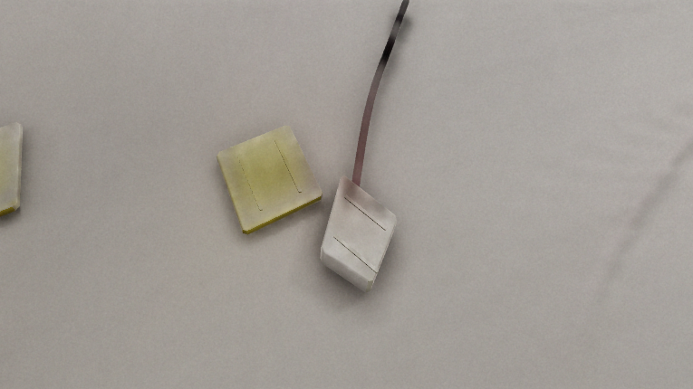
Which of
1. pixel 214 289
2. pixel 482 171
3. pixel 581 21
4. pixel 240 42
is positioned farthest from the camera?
pixel 581 21

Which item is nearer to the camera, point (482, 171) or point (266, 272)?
point (266, 272)

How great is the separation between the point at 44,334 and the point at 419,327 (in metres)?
0.081

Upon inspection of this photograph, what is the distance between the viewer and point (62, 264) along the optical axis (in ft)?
0.401

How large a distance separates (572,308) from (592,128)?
6.2cm

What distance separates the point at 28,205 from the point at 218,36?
7.6 cm

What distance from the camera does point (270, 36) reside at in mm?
172

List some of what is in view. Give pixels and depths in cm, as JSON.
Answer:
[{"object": "white connector", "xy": [360, 260], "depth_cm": 12.1}, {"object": "yellow-green square block", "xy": [264, 181], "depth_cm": 13.6}]

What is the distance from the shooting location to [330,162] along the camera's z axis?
0.476 ft

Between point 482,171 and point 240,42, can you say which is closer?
point 482,171

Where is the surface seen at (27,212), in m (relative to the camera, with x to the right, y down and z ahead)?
(-0.078, 0.004, 0.129)

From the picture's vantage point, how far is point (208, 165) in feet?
0.464

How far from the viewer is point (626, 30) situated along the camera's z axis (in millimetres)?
189

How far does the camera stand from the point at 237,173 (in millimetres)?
137

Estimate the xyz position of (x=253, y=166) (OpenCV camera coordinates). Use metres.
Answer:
(-0.024, -0.007, 0.139)

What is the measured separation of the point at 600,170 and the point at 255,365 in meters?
0.108

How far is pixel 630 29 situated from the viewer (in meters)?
0.189

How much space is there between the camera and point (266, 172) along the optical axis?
13.8 cm
